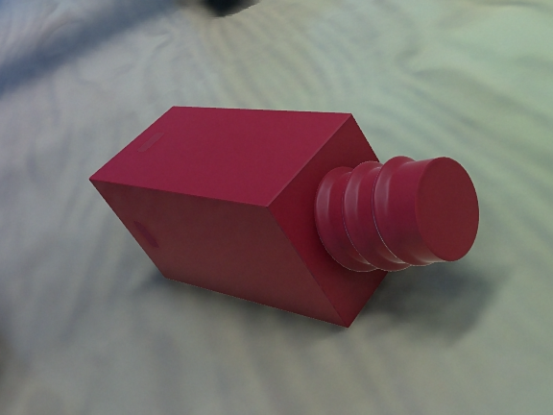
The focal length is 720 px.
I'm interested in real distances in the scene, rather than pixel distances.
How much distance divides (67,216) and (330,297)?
0.128 m

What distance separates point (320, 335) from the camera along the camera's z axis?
0.163 m

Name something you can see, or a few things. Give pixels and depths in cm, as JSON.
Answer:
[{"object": "red leg", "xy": [303, 235], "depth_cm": 15.5}]

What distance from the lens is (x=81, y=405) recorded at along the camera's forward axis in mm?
172

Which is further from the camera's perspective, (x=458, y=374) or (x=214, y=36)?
(x=214, y=36)

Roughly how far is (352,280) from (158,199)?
0.165 ft

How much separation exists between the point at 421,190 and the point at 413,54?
0.435 ft

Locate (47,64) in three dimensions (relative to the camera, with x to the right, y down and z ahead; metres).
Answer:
(-0.129, -0.080, 0.409)

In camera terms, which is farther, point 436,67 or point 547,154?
point 436,67

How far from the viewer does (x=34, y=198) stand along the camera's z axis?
27.4 centimetres

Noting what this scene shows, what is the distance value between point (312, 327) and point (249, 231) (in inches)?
1.08

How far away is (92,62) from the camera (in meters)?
0.383

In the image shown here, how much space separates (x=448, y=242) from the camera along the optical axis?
0.468ft

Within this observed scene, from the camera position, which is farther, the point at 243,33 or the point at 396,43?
the point at 243,33

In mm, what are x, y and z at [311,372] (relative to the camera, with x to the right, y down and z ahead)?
(8, 35, 155)

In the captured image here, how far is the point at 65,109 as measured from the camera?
339 millimetres

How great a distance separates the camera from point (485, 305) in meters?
0.153

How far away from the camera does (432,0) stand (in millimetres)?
291
